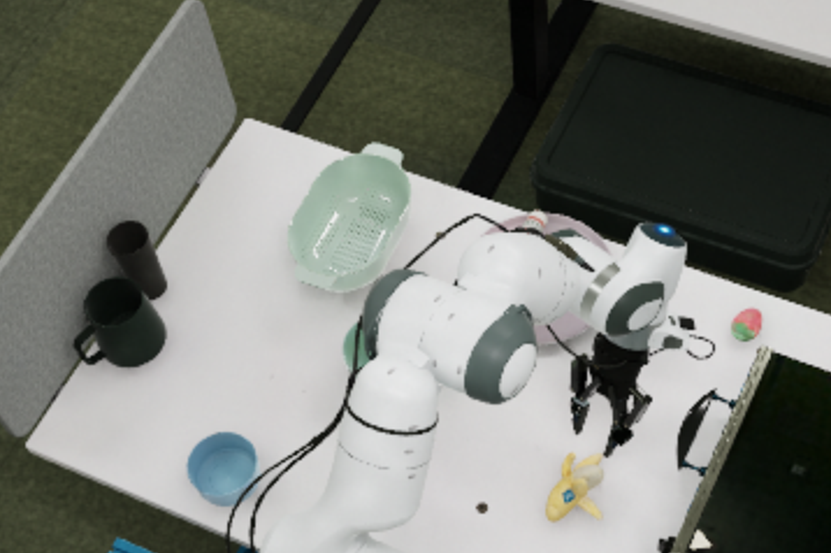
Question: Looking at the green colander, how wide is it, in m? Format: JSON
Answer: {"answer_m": 0.19}

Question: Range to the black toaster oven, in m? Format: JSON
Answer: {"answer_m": 1.93}

